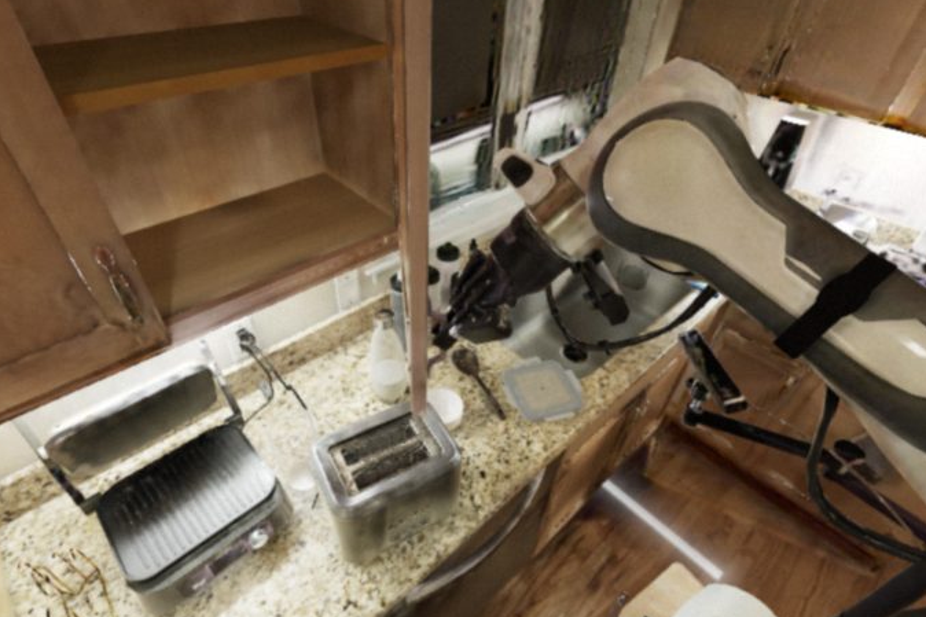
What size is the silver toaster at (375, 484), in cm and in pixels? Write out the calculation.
Real span ≈ 26.2 cm
Edge pixels: (323, 507), (460, 449)
Apparent span = sqrt((460 - 323)^2 + (507 - 449)^2) = 149 px
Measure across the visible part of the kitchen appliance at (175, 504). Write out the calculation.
Real span ≈ 37.7 cm
Edge pixels: (116, 394), (215, 578)
Apparent span = sqrt((215 - 116)^2 + (578 - 394)^2) = 209 px
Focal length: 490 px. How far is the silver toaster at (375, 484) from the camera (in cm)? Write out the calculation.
Depth = focal length * real span / apparent span = 490 * 26.2 / 149 = 86.2 cm
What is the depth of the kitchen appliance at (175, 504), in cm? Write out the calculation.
Depth = focal length * real span / apparent span = 490 * 37.7 / 209 = 88.4 cm
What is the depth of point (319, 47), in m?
0.722
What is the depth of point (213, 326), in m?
0.747
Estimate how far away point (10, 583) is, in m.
0.905
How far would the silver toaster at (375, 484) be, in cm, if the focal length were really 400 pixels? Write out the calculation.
Depth = focal length * real span / apparent span = 400 * 26.2 / 149 = 70.3 cm
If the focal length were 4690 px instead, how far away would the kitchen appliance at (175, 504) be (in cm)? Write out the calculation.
Depth = focal length * real span / apparent span = 4690 * 37.7 / 209 = 846.0 cm
